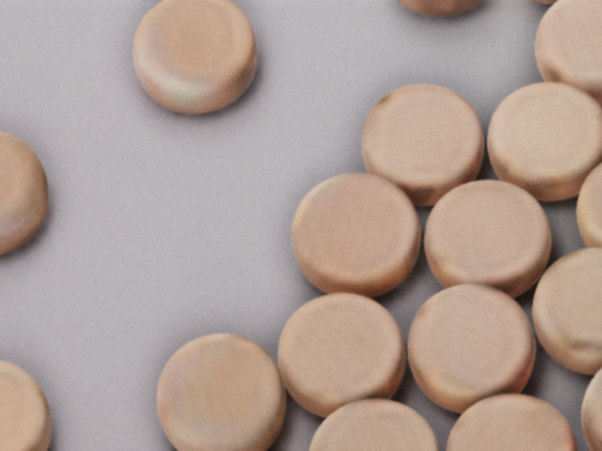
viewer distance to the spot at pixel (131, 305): 0.669 m.
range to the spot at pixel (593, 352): 0.645 m.
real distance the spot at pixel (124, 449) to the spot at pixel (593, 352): 0.099 m.
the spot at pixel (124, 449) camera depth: 0.652 m.
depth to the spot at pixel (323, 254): 0.660 m.
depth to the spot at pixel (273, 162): 0.684 m.
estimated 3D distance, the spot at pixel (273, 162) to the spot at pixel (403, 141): 0.031 m.
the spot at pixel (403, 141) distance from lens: 0.672 m.
